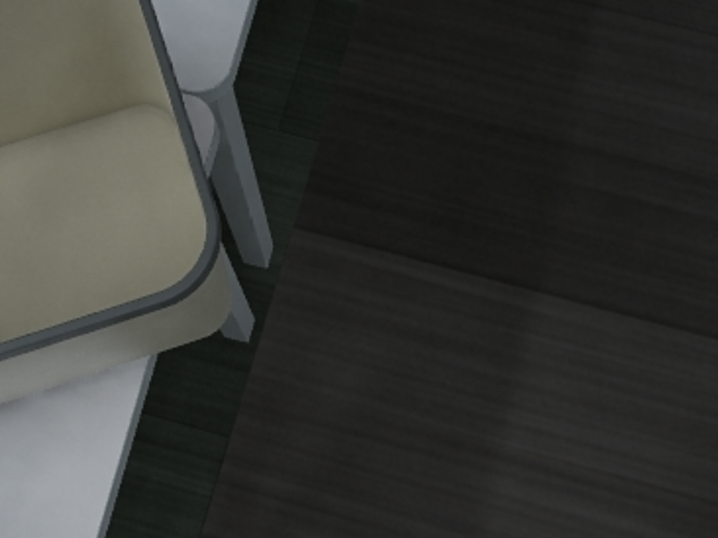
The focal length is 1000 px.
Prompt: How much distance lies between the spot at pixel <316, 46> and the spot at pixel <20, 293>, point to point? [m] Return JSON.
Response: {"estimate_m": 0.99}

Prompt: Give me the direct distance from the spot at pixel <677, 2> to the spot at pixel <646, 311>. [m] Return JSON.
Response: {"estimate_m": 0.53}

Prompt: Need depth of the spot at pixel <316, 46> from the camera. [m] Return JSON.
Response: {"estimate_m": 1.70}

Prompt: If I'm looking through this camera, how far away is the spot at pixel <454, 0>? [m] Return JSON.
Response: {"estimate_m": 1.72}

